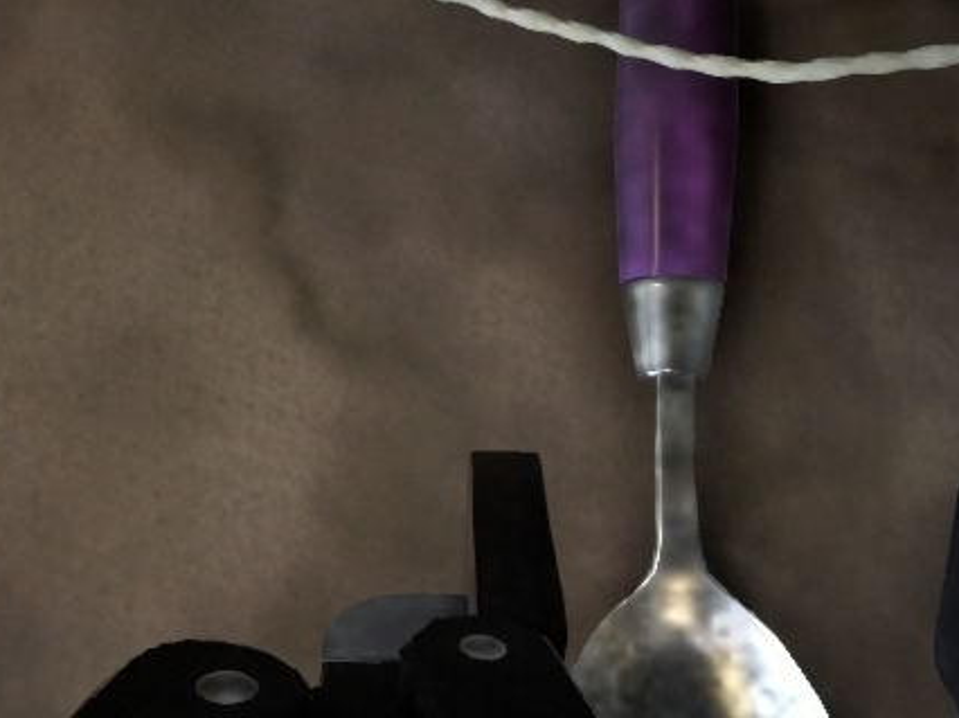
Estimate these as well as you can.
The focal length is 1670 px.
<question>In the wrist view, how should the gripper be shifted to sit in line with the string near (944, 55) (centimetres)? Format: JSON Count left and down as positive.</question>
<answer>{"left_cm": -2.2, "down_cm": -4.7}</answer>
<question>In the wrist view, how should the gripper be shifted to sit in line with the point at (467, 379) (centimetres)? Format: JSON Use signs: + is left and down.</question>
<answer>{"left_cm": 2.6, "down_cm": -0.3}</answer>
<question>In the wrist view, how should the gripper be shifted to sit in line with the point at (491, 149) (centimetres)? Format: JSON Positive means left and down.</question>
<answer>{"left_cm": 2.3, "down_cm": -2.9}</answer>
<question>In the wrist view, how should the gripper be shifted to sit in line with the point at (100, 145) (centimetres)? Format: JSON Count left and down as positive.</question>
<answer>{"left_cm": 7.3, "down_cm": -2.9}</answer>
<question>What distance along the pointing axis separates the jaws from the point at (491, 149) (centimetres)? Format: JSON</question>
<answer>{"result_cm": 5.7}</answer>
<question>Tell me the distance from the viewpoint to the point at (467, 379). Measure in centimetres. Format: JSON</question>
<answer>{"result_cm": 20.9}</answer>
<question>Tell me how much farther the gripper must advance to line up with the string near (944, 55). Measure in centimetres. Format: JSON</question>
<answer>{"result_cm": 1.9}</answer>
